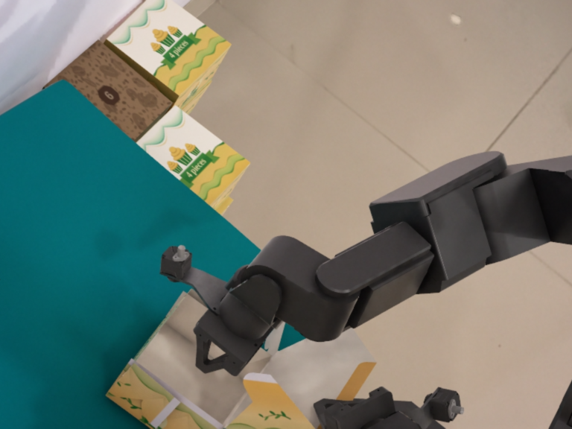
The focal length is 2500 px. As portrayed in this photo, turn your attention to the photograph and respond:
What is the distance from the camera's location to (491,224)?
267.3 centimetres

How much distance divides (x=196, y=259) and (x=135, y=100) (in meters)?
0.308

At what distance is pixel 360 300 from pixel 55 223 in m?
0.408

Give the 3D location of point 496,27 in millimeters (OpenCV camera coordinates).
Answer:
(334, -296, 3961)

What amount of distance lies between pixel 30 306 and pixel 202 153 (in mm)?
448

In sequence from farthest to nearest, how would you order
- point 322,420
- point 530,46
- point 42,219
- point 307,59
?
point 530,46, point 307,59, point 42,219, point 322,420

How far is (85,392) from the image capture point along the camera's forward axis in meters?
2.645

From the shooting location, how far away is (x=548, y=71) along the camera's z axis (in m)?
3.950

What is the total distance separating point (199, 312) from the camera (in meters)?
2.717

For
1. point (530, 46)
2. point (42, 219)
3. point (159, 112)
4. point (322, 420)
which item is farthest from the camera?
point (530, 46)

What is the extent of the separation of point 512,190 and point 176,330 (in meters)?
0.403

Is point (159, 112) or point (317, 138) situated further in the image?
point (317, 138)

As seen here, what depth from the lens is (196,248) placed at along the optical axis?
285.1cm

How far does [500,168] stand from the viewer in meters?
2.685

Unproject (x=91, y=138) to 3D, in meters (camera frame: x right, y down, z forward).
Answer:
(-0.224, -0.088, 2.887)

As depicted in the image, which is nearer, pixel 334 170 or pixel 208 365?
pixel 208 365

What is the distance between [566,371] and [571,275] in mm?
189

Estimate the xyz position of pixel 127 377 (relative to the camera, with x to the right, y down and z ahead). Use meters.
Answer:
(-0.166, 0.172, 2.622)

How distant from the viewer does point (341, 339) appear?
2.699 meters

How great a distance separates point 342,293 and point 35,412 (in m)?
0.352

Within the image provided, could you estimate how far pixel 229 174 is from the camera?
3.058 meters

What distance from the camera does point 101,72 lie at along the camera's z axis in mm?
3073

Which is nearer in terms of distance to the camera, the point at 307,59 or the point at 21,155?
the point at 21,155
